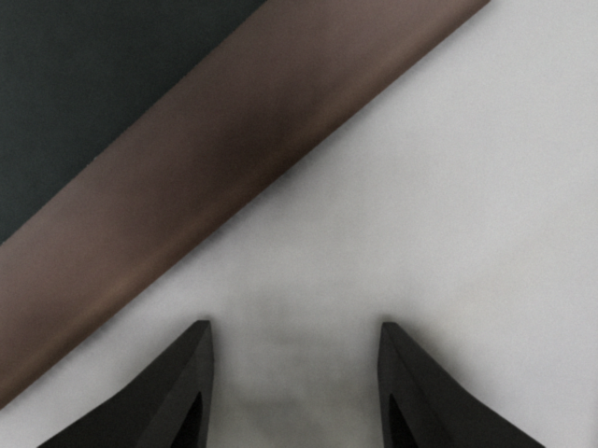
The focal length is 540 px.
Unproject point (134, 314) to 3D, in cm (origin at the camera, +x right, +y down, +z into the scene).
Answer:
(-3.6, 2.0, 11.8)

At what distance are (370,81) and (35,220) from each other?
63 mm

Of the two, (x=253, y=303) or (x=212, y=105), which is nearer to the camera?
(x=212, y=105)

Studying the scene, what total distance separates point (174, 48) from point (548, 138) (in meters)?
0.07

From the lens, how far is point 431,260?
0.11 metres

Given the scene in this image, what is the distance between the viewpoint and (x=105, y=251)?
0.10 meters

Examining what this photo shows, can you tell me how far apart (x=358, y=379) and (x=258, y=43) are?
0.08m

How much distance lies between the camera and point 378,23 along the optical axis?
0.288 feet

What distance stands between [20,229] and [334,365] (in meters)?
0.07

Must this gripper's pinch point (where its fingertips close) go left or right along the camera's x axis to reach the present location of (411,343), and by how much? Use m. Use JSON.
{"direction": "right", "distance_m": 0.022}

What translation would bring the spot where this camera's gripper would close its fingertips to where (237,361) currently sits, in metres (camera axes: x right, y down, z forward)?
(-0.013, 0.005, 0.004)

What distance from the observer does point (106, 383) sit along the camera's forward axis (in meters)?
0.12

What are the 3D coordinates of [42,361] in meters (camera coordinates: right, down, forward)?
(-0.052, 0.028, 0.108)

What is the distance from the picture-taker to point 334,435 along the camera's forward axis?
0.414 feet

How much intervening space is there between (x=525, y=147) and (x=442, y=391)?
0.177ft

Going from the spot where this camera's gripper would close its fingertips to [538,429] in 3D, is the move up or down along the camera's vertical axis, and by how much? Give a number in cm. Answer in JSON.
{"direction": "down", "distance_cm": 2.2}

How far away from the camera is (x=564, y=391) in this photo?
122mm

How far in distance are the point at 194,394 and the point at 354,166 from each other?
0.175ft

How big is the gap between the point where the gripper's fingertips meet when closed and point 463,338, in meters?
0.04

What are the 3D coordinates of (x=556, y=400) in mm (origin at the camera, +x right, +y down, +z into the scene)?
(59, 41, 123)

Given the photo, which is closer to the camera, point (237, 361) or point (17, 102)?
point (17, 102)

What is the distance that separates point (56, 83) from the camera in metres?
0.08

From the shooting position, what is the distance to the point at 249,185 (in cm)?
9.8

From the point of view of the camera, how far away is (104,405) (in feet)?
0.25
